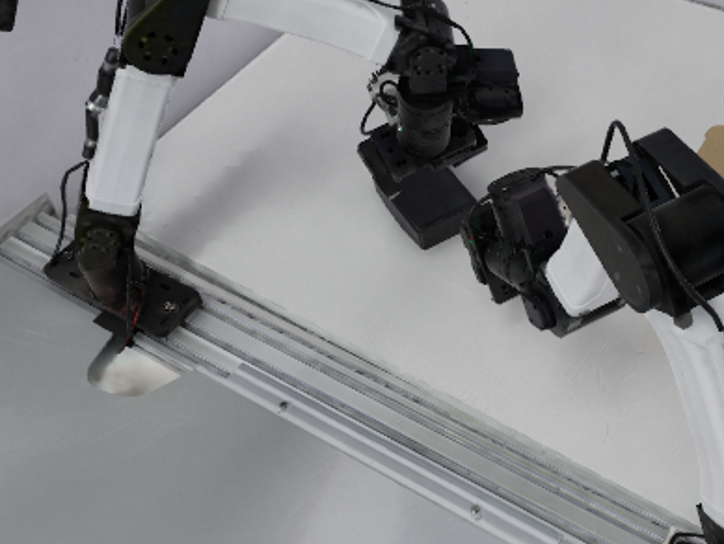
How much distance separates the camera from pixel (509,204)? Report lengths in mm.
Approximately 1108mm

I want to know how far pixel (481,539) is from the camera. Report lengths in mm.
Approximately 1115mm

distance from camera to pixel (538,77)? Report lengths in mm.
Approximately 1573mm

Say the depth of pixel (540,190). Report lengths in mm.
Approximately 1095mm

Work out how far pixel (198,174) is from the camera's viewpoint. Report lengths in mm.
Approximately 1563mm

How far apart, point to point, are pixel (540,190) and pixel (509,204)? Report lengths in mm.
Approximately 32mm

